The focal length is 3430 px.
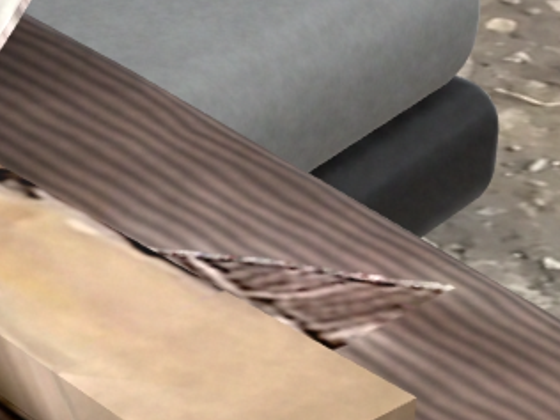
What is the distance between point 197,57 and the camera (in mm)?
1528

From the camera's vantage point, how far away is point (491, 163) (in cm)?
172.1

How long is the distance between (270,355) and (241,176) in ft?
0.400

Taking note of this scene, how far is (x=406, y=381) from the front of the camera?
32.42 inches

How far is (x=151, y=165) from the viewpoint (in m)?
0.914

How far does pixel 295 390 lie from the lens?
0.785 metres

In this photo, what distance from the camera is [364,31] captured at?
1.597m

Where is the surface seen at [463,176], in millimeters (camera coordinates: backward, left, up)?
(-1698, -91, 17)

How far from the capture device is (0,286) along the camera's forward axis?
0.819m

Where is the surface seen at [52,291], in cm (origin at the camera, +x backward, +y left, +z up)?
(-81.8, 5.4, -1.9)

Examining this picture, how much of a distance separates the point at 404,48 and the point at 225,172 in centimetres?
71.5

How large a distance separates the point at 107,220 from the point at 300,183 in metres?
0.057

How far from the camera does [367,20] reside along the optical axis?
1.602 metres

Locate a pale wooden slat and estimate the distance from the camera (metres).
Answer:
(222, 408), 0.776 metres
